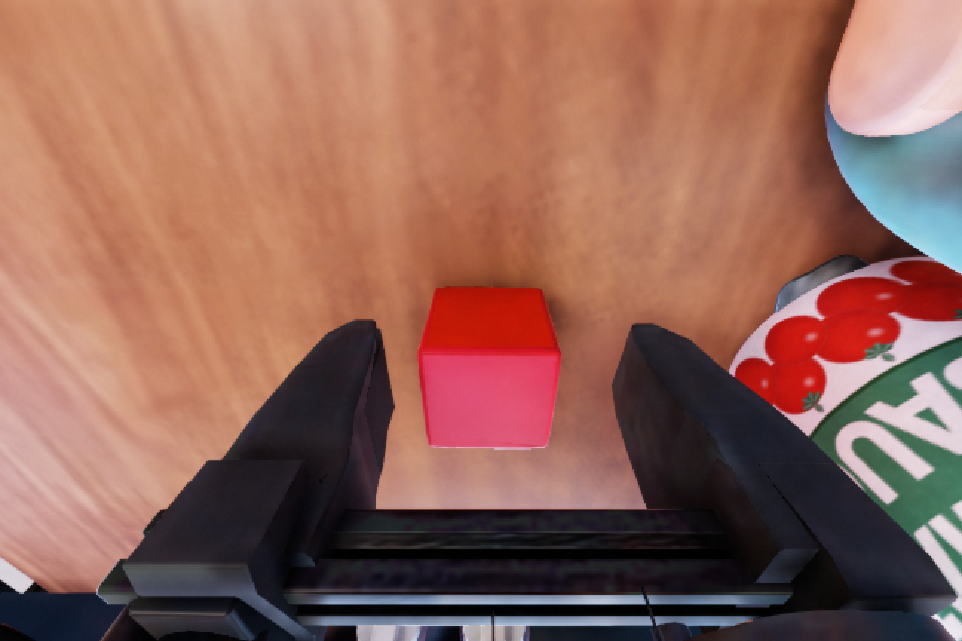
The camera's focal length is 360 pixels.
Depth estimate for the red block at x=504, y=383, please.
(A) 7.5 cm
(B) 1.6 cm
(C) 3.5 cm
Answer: (A)
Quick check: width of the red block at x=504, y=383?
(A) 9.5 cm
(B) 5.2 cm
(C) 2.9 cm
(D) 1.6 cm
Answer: (C)
